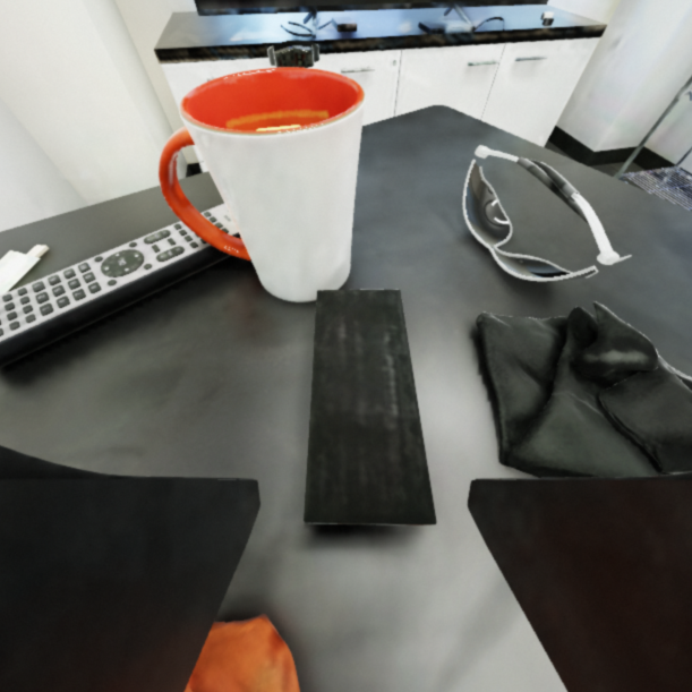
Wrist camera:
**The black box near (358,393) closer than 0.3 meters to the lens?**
Yep.

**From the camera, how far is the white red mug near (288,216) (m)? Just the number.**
0.150

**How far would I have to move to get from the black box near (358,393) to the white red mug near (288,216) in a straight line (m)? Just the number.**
0.100

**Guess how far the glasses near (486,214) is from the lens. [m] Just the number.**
0.259

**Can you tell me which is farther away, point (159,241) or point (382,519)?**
point (159,241)

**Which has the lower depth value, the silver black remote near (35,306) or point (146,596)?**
point (146,596)

